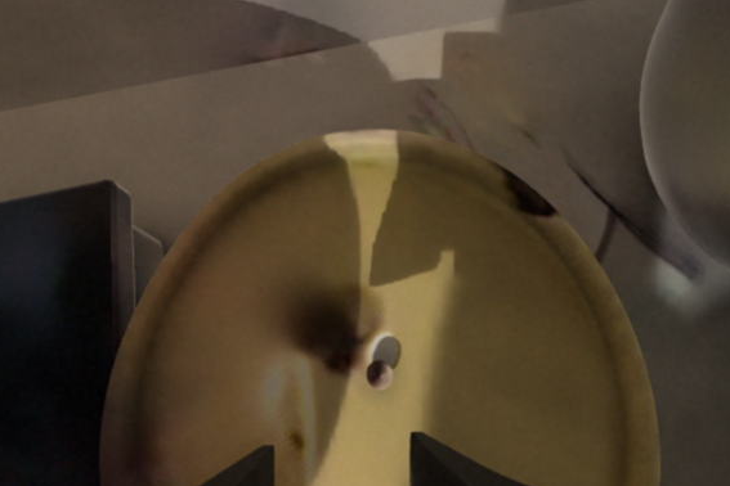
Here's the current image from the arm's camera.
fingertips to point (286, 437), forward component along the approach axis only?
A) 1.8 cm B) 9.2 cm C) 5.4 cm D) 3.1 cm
C) 5.4 cm
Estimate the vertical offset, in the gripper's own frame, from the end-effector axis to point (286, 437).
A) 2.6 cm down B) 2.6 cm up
A) 2.6 cm down
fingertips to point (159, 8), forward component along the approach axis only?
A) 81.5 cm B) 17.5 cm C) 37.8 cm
B) 17.5 cm
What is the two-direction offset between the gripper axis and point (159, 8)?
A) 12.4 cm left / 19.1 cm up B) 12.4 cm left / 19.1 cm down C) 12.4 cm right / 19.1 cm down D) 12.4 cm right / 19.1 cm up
A) 12.4 cm left / 19.1 cm up
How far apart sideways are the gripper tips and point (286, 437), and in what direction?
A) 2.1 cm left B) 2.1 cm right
A) 2.1 cm left
